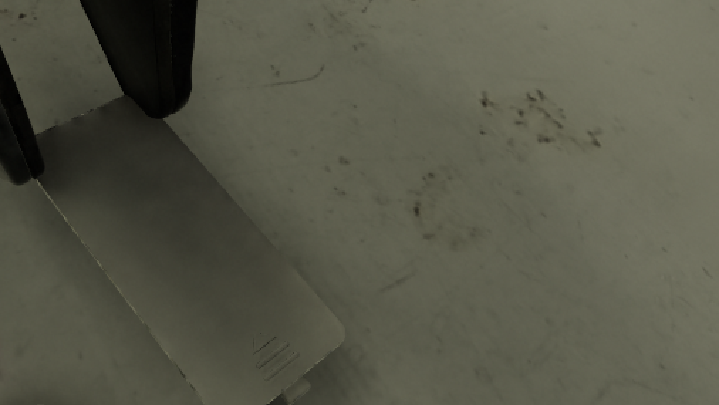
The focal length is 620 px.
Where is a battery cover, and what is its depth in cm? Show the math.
Pixel: (243, 294)
Endpoints: (125, 299), (242, 210)
Span in pixels = √((242 - 125)² + (299 - 210)²) = 147 px
True span ≈ 2.4 cm
Depth = focal length · true span / span in pixels = 620 · 2.4 / 147 = 10.1 cm
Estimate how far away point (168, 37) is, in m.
0.095
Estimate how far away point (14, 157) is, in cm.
9.0
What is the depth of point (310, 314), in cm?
9.8
